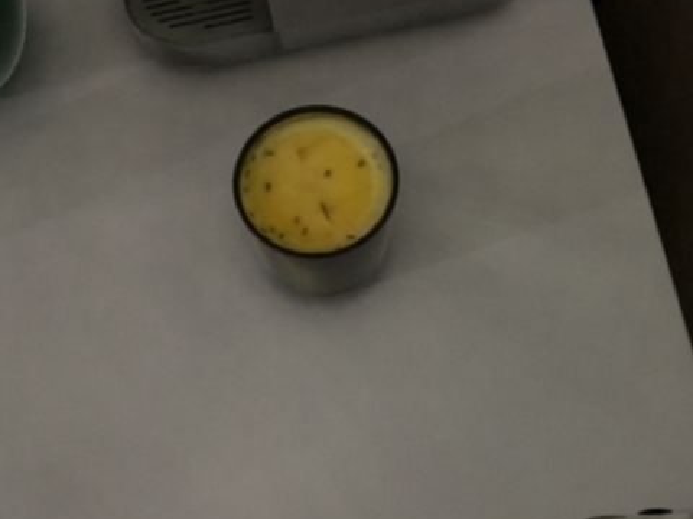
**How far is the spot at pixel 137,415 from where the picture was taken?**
Around 17.7 inches.

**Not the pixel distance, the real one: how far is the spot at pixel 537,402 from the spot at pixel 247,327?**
Around 7.3 inches.

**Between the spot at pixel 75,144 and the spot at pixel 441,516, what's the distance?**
Around 13.9 inches.

